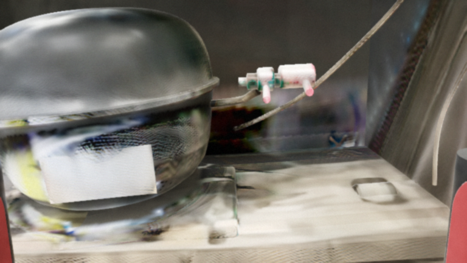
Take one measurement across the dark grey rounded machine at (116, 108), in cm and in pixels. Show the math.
Real span: about 17.1 cm
Opposite edges: (115, 7), (119, 241)
Span in pixels = sqrt((119 - 115)^2 + (241 - 7)^2) = 234 px
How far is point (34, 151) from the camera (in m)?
0.217
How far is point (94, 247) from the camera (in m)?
0.248
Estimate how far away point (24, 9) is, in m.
0.392
